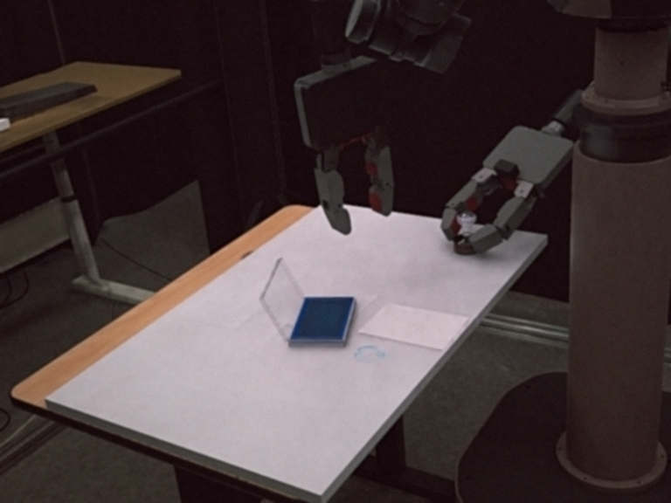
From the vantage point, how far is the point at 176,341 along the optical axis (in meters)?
1.48

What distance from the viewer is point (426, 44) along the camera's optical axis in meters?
1.15

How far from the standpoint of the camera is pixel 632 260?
1.40m

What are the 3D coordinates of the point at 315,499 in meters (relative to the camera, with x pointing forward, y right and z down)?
(1.126, -0.024, 0.305)

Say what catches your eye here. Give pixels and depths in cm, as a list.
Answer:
- white paper sheet [405,324]: 146.4 cm
- black round stamp [464,238]: 166.8 cm

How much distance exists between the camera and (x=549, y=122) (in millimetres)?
1726

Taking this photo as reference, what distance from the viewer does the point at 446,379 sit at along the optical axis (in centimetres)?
237.1

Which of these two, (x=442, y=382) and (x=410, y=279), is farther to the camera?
(x=442, y=382)

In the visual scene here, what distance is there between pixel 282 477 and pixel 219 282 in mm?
571

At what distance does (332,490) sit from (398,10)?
0.60 m

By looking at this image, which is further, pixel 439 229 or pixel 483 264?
pixel 439 229

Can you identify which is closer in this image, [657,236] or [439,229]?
[657,236]

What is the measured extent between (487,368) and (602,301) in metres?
0.98

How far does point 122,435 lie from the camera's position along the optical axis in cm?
129.5

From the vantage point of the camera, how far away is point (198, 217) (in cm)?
349.8

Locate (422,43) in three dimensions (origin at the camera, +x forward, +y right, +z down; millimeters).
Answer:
(1150, 109, -262)

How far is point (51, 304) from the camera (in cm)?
295.3

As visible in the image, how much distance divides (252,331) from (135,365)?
0.635 feet
